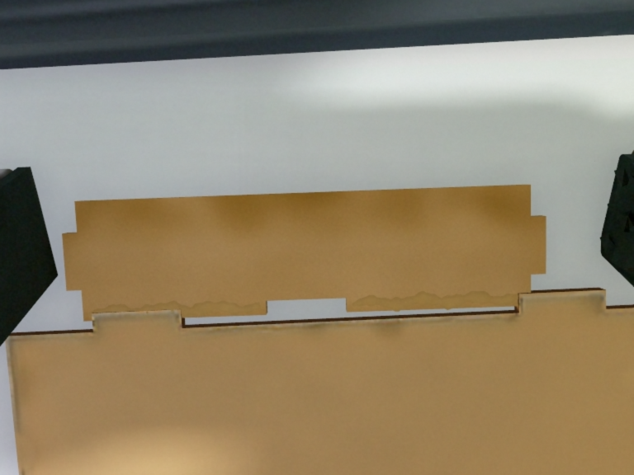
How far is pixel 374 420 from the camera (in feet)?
0.331

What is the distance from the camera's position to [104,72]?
0.098m

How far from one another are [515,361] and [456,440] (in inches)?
0.69

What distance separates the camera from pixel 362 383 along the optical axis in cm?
10.0

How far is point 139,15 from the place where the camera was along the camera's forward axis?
8.2 cm

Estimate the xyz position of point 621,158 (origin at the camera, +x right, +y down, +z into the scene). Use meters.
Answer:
(0.049, -0.013, 0.092)

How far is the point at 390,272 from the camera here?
9.9cm

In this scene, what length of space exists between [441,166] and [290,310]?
0.037 metres

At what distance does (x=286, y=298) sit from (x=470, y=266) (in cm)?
3.2

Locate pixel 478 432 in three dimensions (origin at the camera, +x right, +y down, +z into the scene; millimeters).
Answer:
(28, 34, 101)

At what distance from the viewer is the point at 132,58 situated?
0.096m

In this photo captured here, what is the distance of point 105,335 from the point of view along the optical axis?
10.0cm

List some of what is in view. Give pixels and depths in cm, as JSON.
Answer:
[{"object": "tan wooden strip", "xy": [395, 242], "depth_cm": 9.8}]

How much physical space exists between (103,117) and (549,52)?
77 millimetres

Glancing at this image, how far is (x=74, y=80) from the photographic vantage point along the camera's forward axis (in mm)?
98
